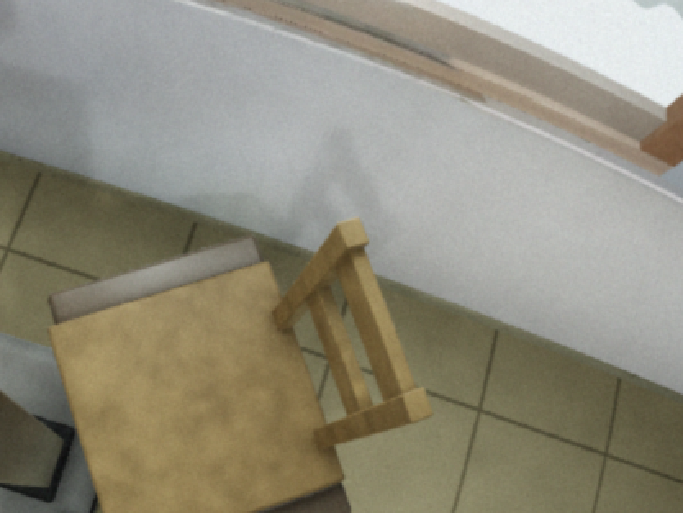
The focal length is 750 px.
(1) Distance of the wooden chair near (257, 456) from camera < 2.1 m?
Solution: yes
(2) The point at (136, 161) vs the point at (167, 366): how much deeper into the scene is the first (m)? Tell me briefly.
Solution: Depth difference is 0.44 m.
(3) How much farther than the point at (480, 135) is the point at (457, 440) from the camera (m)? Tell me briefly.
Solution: It's 0.64 m farther away.
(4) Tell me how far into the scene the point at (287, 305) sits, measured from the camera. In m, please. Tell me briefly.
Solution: 1.16 m, roughly.
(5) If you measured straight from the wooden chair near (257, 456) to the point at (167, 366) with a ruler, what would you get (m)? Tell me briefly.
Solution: Roughly 0.21 m.
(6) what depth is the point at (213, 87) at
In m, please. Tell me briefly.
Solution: The camera is 1.28 m from the point at (213, 87).
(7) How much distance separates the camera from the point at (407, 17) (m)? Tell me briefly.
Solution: Depth: 1.03 m.
